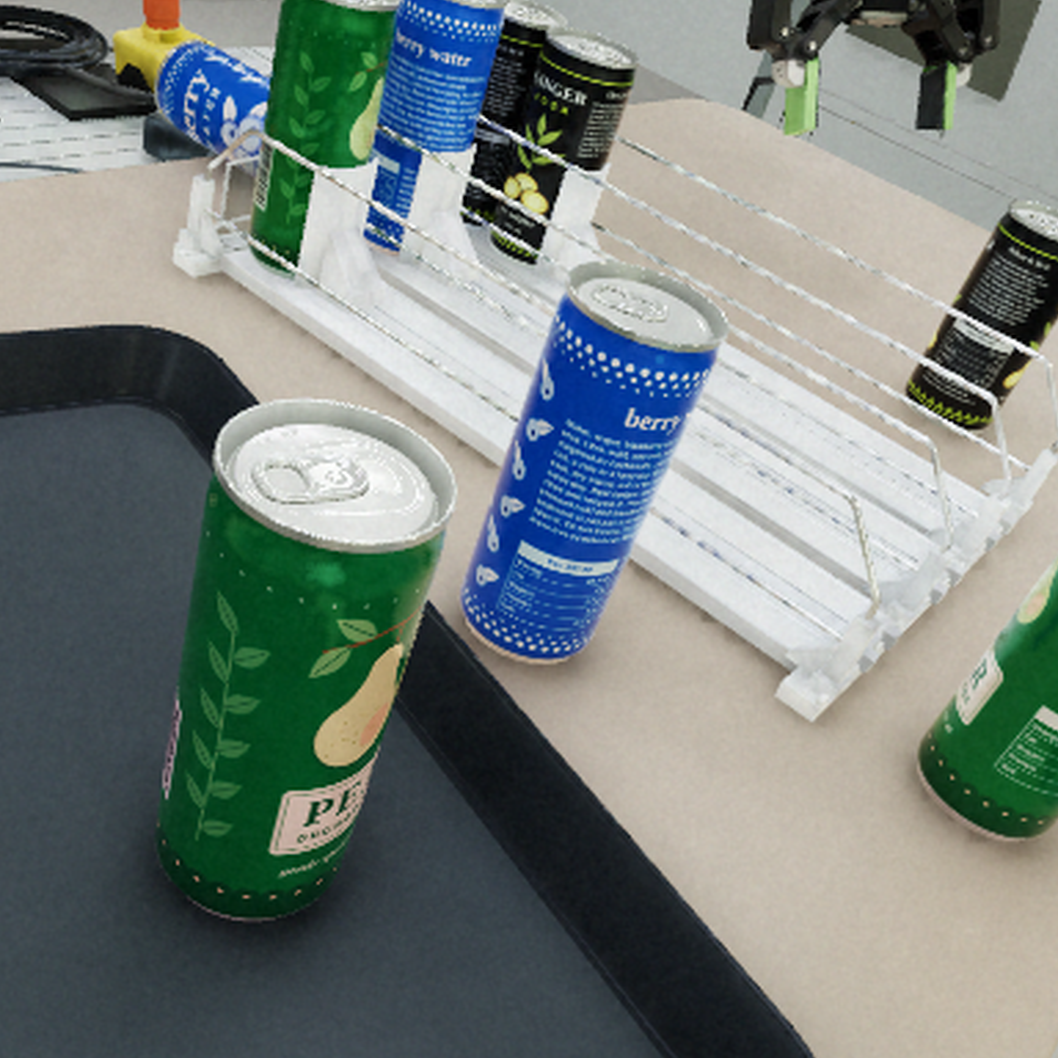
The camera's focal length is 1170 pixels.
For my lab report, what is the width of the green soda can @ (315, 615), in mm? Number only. 49
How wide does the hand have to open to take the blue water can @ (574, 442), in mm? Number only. 50
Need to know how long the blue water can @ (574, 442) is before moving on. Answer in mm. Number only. 139
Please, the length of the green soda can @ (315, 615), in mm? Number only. 133
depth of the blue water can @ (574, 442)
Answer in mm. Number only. 363
